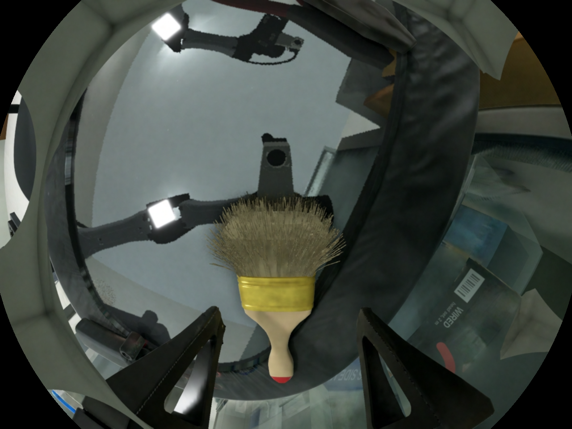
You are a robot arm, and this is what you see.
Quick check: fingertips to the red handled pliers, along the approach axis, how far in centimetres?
~4.3cm
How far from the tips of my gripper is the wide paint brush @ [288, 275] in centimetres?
~2.8cm
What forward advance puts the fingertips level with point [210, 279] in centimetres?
~4.1cm
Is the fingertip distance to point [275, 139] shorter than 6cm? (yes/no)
No
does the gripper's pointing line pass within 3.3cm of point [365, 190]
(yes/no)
No
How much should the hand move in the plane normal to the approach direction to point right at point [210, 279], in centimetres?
Left by 5.8cm, then down by 1.4cm
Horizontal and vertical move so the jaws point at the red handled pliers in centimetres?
Right by 5.1cm, then up by 15.1cm
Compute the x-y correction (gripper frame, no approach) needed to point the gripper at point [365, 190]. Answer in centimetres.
Right by 4.5cm, then up by 5.0cm
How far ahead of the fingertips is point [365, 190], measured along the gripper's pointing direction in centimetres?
~5.1cm
